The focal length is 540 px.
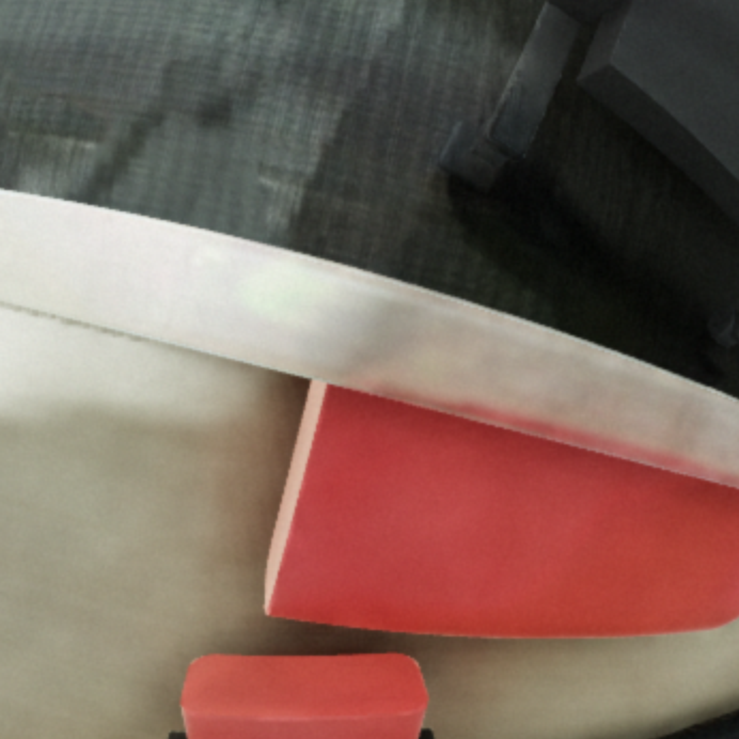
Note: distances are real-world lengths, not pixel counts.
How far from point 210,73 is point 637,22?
1.953 ft

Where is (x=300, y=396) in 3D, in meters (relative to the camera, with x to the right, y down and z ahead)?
(-0.012, 0.005, 0.093)

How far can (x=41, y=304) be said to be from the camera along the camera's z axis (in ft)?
0.18

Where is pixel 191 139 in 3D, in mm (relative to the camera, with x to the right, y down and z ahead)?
(-241, -325, 684)

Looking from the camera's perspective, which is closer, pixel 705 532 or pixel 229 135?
pixel 705 532

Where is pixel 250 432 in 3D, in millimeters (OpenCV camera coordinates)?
(-21, 11, 93)

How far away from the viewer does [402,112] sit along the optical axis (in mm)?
725

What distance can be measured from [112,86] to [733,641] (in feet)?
2.83

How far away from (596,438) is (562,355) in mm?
13

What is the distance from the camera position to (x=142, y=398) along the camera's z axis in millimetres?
89

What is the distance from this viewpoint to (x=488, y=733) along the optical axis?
0.12 meters

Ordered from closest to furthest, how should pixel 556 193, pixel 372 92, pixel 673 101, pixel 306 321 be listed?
pixel 306 321 < pixel 673 101 < pixel 372 92 < pixel 556 193

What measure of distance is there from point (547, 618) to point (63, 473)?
92 millimetres

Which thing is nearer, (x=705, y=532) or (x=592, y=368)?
(x=592, y=368)

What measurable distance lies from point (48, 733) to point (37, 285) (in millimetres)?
119

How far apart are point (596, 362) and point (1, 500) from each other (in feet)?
0.35

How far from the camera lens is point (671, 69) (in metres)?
0.57

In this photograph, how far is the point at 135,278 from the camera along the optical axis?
0.187ft

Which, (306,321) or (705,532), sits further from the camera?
(705,532)

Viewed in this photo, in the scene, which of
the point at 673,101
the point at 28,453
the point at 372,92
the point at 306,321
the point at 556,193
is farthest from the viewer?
the point at 556,193

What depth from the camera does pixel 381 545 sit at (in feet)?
0.25

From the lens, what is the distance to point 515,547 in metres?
0.08

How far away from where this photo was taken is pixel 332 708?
0.08 m
